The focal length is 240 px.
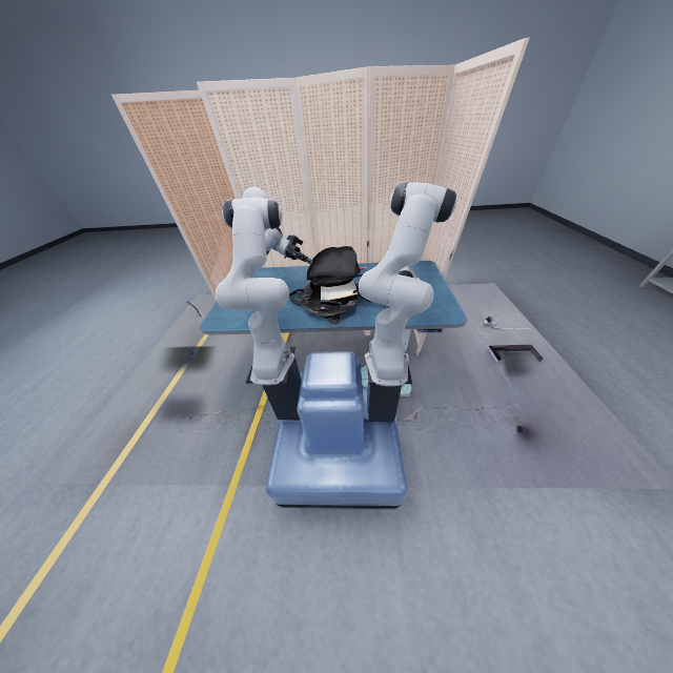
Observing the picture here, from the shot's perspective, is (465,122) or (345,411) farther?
(465,122)

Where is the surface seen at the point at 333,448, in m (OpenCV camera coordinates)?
(-0.013, 0.538, 1.146)

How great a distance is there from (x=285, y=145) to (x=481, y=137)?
1.044 meters

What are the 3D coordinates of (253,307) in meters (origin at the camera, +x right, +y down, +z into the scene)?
(-0.289, -0.101, 0.836)

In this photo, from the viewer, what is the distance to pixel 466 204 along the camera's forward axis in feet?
4.099

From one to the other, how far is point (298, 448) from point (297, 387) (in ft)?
1.015

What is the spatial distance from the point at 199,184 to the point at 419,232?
1687mm

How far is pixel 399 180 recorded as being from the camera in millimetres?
1502

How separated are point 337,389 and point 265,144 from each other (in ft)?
4.782

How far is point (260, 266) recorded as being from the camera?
33.58 inches

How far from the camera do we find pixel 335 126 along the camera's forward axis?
1.320 metres

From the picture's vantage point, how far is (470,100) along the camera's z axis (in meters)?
1.186

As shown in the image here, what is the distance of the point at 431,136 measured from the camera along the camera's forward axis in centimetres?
142.7

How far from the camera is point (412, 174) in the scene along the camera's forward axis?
151.5 centimetres

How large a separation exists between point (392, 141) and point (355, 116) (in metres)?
0.243

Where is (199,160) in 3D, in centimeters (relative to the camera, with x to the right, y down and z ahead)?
(-90.9, -116.7, 158.2)

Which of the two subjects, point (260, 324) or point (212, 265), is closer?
point (260, 324)

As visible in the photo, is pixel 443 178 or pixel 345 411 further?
pixel 443 178

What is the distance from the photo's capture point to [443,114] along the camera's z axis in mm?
1377

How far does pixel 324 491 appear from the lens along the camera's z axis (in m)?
1.072

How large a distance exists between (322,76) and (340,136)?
0.251 m

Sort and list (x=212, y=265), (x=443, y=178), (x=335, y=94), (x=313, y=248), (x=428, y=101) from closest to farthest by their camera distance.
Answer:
(x=335, y=94) → (x=428, y=101) → (x=443, y=178) → (x=313, y=248) → (x=212, y=265)

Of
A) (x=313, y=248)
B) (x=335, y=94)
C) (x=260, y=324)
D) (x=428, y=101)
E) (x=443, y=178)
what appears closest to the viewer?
(x=260, y=324)
